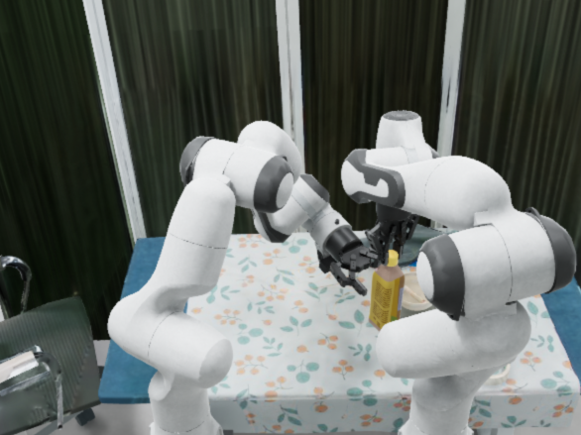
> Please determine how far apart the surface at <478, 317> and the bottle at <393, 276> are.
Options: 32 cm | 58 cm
58 cm
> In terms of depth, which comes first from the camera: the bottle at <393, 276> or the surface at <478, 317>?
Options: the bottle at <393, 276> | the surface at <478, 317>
the surface at <478, 317>
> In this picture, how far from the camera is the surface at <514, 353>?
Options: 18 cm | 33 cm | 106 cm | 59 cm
106 cm
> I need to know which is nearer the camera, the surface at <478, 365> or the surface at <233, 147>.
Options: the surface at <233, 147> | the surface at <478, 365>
the surface at <478, 365>
